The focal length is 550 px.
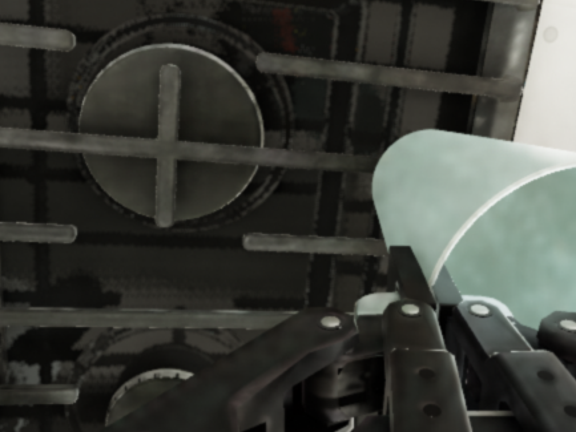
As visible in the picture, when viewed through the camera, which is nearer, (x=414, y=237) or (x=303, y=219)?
(x=414, y=237)

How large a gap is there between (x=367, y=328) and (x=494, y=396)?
1.33 inches

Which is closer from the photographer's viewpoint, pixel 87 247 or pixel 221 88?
pixel 221 88

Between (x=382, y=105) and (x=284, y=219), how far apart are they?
0.105 meters

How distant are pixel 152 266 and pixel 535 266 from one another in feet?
0.844

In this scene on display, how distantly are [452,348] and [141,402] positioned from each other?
305mm

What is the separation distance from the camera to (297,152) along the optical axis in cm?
30.4

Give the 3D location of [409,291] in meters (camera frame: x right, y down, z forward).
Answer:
(0.030, 0.019, 0.134)

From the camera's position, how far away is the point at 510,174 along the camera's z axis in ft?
0.452

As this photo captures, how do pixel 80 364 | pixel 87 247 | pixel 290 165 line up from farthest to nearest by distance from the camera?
1. pixel 80 364
2. pixel 87 247
3. pixel 290 165

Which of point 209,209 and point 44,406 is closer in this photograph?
point 209,209

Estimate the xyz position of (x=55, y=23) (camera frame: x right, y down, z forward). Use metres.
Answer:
(-0.136, -0.114, 0.334)

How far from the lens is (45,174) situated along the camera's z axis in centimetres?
36.1

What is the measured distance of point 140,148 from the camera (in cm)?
29.7

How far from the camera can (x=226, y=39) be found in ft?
1.109

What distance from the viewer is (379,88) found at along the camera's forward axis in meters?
0.338

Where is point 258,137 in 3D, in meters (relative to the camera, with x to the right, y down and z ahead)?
(-0.017, -0.048, 0.334)

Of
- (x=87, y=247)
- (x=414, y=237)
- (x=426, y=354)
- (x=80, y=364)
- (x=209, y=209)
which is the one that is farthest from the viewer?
(x=80, y=364)

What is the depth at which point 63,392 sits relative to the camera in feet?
1.114

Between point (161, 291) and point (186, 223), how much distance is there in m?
0.054

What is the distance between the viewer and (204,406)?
0.093 m

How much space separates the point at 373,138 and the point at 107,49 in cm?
17.1

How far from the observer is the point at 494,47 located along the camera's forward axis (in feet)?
0.974
